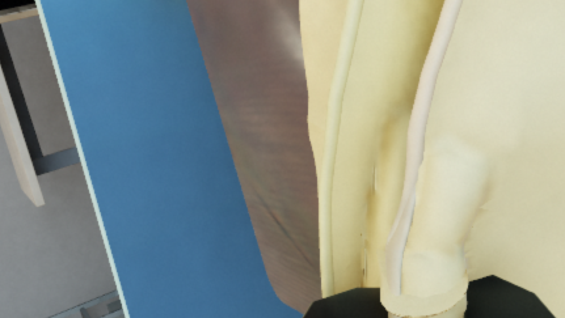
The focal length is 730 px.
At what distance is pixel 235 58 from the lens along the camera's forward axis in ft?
1.089

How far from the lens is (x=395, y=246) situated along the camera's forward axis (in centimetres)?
9.0

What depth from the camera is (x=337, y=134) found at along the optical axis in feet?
0.314

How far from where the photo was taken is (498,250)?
0.310ft

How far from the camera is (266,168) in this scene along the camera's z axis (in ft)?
1.118

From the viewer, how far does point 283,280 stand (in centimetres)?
37.1

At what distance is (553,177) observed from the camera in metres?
0.091

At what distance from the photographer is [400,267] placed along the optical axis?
0.088m
